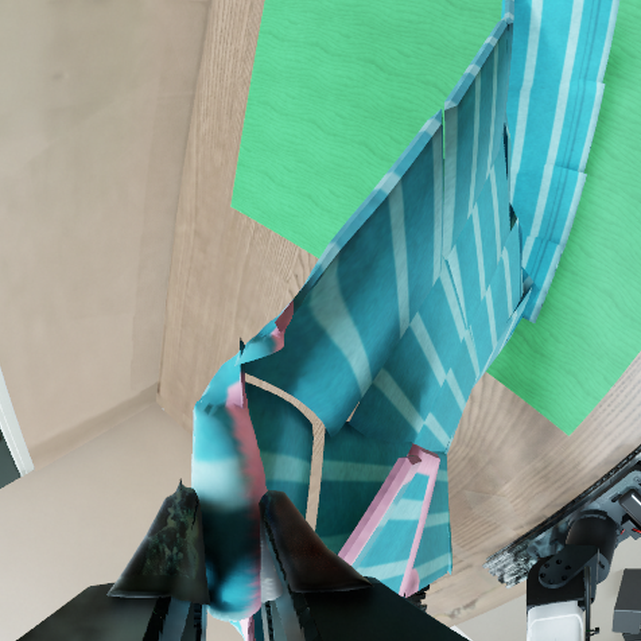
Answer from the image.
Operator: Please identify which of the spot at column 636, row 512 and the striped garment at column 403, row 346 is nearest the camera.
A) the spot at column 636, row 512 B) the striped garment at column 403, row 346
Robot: B) the striped garment at column 403, row 346
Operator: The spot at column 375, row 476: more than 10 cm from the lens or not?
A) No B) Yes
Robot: B) Yes
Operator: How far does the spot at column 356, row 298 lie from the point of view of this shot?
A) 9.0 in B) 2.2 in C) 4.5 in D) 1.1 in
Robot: C) 4.5 in
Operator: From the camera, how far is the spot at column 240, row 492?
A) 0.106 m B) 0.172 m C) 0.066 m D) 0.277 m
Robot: C) 0.066 m
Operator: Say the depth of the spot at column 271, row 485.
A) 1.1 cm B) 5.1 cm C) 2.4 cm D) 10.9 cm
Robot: D) 10.9 cm
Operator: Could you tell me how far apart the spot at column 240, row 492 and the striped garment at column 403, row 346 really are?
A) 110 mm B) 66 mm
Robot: A) 110 mm
